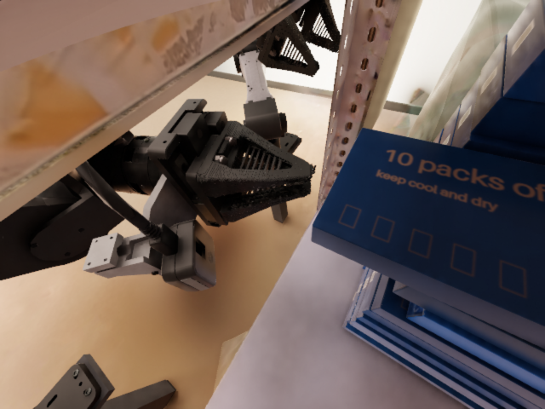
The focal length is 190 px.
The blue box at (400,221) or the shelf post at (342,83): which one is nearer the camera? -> blue box
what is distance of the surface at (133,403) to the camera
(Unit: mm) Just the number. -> 410
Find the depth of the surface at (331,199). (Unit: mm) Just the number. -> 127
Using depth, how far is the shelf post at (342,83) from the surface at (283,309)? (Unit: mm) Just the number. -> 341
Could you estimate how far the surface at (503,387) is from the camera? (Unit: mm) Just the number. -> 143
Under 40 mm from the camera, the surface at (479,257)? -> nope
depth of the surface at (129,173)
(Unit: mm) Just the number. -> 162
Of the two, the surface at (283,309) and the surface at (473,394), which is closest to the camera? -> surface at (473,394)
